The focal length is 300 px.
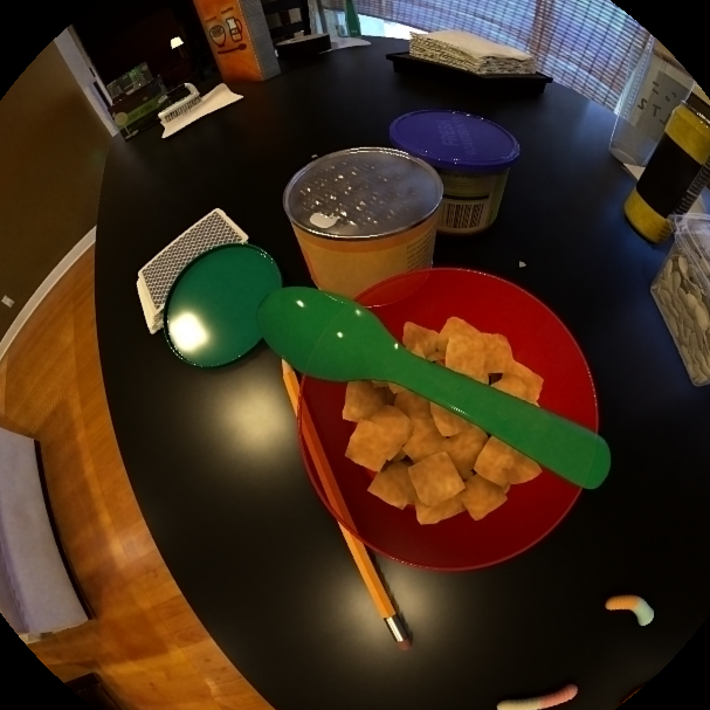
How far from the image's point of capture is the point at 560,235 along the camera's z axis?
190 millimetres

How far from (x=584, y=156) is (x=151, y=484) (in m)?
0.538

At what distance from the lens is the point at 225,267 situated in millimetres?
190

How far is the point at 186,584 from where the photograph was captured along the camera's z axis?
0.124 m

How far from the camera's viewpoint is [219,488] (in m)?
0.147

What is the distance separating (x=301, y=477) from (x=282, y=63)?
0.936 meters

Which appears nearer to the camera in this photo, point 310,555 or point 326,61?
point 310,555

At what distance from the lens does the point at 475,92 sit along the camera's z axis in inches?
12.18

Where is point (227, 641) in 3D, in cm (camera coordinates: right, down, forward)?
(-7.5, 16.8, 10.8)

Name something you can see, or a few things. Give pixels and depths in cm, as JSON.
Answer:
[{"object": "clear plastic container", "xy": [667, 288], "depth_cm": 13.8}, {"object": "tin can", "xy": [366, 267], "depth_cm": 14.4}, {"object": "green lid", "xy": [225, 309], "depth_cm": 18.2}, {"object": "green spoon", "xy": [302, 324], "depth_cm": 12.0}]

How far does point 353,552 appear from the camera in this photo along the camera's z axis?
0.122 m

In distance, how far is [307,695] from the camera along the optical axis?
91mm

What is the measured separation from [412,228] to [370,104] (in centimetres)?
33.7

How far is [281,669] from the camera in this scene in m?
0.100

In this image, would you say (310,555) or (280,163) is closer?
(310,555)

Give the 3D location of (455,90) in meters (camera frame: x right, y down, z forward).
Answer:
(0.156, -0.413, 0.325)

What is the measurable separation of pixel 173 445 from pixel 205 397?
3.8 cm

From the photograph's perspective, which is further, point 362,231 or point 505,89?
point 505,89
